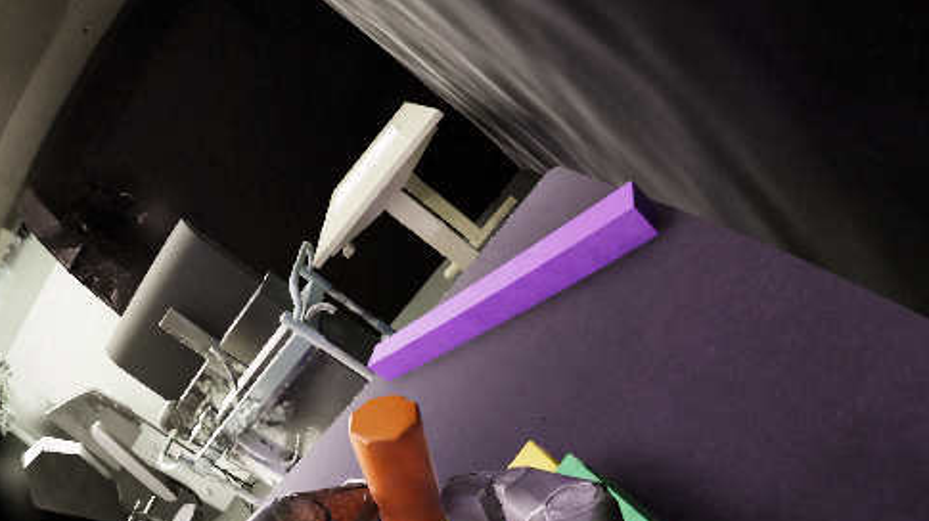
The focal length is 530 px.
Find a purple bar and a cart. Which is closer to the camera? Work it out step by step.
Purple bar: pixel (500, 290), depth ≈ 42.8 cm
Cart: pixel (215, 382), depth ≈ 152.2 cm
Comparison: 42.8 < 152.2
Closer to the camera: purple bar
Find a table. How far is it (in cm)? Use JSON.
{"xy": [403, 154], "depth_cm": 151.6}
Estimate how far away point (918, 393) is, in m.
0.129
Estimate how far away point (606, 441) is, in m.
0.269
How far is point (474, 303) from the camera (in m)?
0.451
